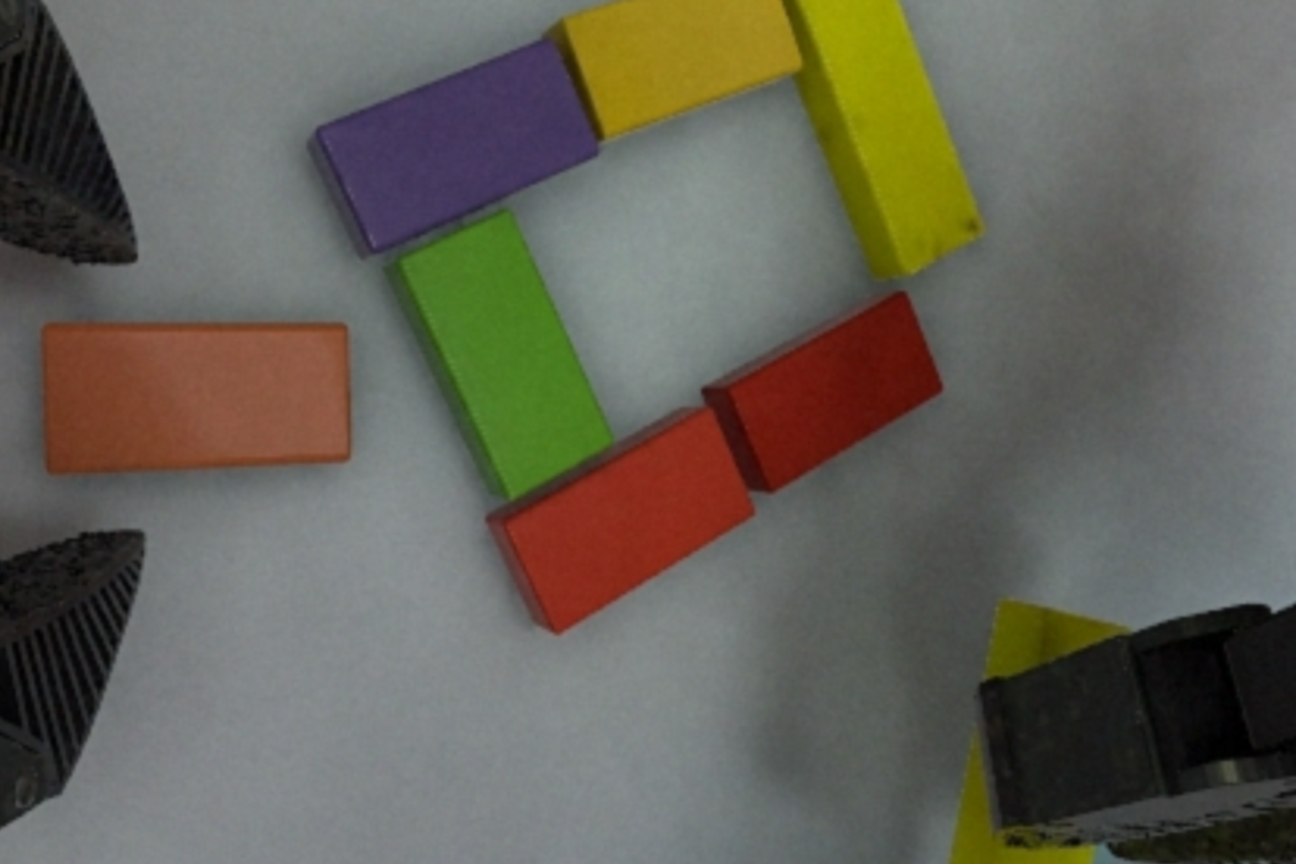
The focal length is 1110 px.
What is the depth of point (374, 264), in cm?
25.6
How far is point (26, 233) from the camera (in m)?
0.17
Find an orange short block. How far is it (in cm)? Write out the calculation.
Position in the image: (117, 414)
Opposite edges: (44, 399), (350, 399)
Size in the image = 350 - 44 = 306 px
Actual size ~ 6.0 cm
Distance from the camera = focal length * actual size / size in the image = 1110 * 6.0 / 306 = 21.8 cm
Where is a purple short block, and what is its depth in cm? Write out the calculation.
Position in the image: (496, 114)
Opposite edges: (331, 197), (575, 93)
Size in the image = sqrt((575 - 331)**2 + (197 - 93)**2) = 265 px
Actual size ~ 6.2 cm
Distance from the camera = focal length * actual size / size in the image = 1110 * 6.2 / 265 = 26.0 cm
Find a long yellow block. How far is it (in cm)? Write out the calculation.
Position in the image: (878, 139)
Opposite edges: (811, 119), (926, 76)
Size in the image = sqrt((926 - 811)**2 + (119 - 76)**2) = 123 px
Actual size ~ 3.2 cm
Distance from the camera = focal length * actual size / size in the image = 1110 * 3.2 / 123 = 28.9 cm
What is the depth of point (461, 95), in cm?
24.9
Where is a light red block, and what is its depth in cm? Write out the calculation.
Position in the image: (593, 505)
Opposite edges: (514, 579), (732, 458)
Size in the image = sqrt((732 - 514)**2 + (579 - 458)**2) = 249 px
Actual size ~ 6.1 cm
Distance from the camera = focal length * actual size / size in the image = 1110 * 6.1 / 249 = 27.2 cm
